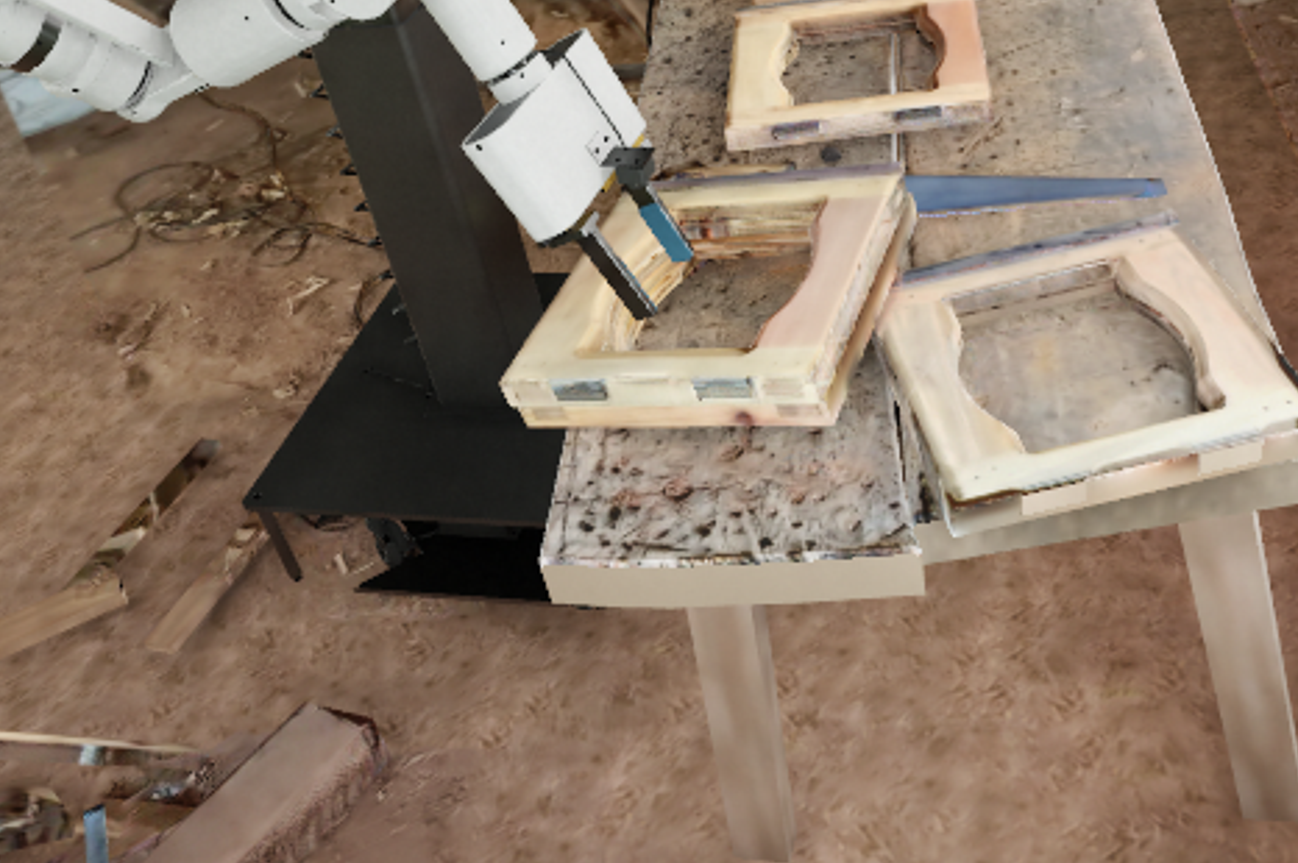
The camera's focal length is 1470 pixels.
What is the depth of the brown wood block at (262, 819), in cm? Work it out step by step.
Real span ≈ 14.4 cm
Edge pixels: (222, 779), (300, 857)
Span in the image = √((300 − 222)² + (857 − 779)²) = 110 px
Depth = focal length × real span ÷ span in the image = 1470 × 14.4 ÷ 110 = 192.4 cm
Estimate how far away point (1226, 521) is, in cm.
140.6
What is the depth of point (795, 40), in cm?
175.7
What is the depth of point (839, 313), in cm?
119.1
